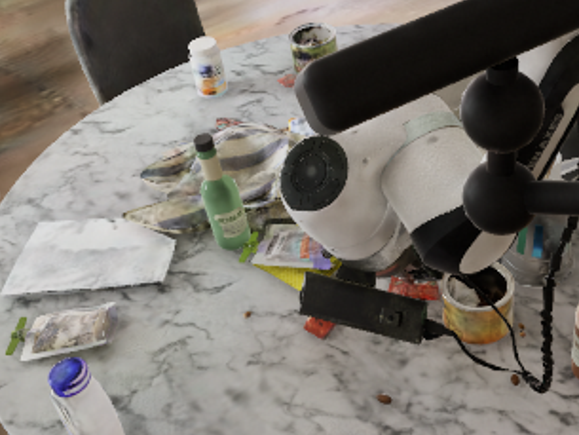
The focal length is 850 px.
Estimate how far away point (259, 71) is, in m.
1.538
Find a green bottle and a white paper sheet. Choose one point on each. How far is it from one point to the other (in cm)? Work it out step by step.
Green bottle: pixel (224, 211), depth ≈ 111.9 cm
White paper sheet: pixel (112, 249), depth ≈ 117.3 cm
Offset across the image ≈ 17.2 cm
Depth offset = 117.3 − 111.9 = 5.4 cm
Distance = √(offset across the image² + depth offset²) = √(17.2² + 5.4²) = 18.0 cm
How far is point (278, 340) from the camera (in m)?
1.034
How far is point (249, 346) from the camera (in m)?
1.031
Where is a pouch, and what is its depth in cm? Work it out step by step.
Position in the image: (65, 333)
Edges: (24, 339), (117, 321)
Size in pixels = √((117 − 24)² + (339 − 321)²) = 95 px
Actual size ≈ 11.2 cm
Depth = focal length × actual size ÷ size in pixels = 850 × 11.2 ÷ 95 = 100.2 cm
